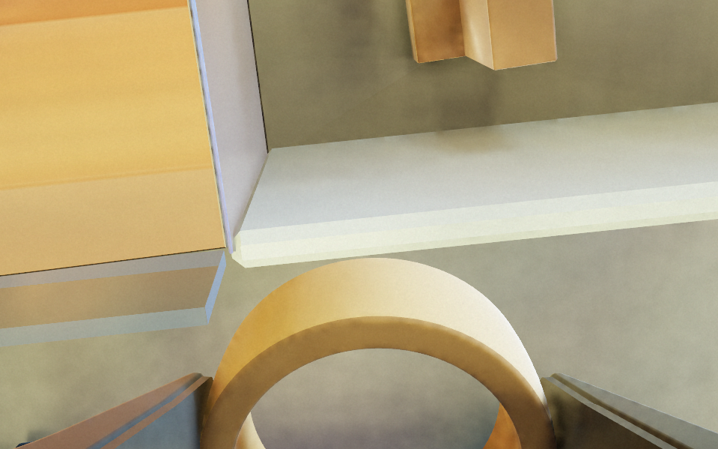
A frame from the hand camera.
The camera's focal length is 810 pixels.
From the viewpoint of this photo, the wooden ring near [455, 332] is 0.085 m away.
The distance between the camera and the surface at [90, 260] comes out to 0.164 m.
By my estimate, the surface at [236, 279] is 0.735 m from the camera.
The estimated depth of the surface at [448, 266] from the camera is 0.738 m.
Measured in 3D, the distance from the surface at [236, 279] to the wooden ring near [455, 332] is 0.663 m.
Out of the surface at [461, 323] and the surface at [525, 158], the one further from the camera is the surface at [525, 158].
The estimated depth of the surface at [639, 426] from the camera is 0.068 m.
